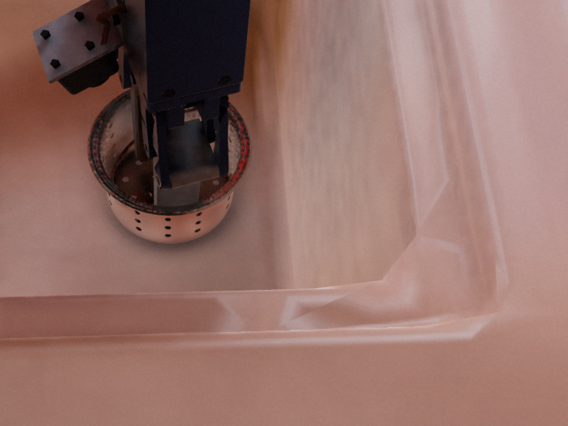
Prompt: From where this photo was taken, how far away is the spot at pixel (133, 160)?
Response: About 57.3 cm.

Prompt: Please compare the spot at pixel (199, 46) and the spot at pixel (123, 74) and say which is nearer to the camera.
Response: The spot at pixel (199, 46).

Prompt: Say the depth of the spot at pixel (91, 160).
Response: About 52.1 cm.

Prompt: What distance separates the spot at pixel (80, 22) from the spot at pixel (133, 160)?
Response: About 13.5 cm.

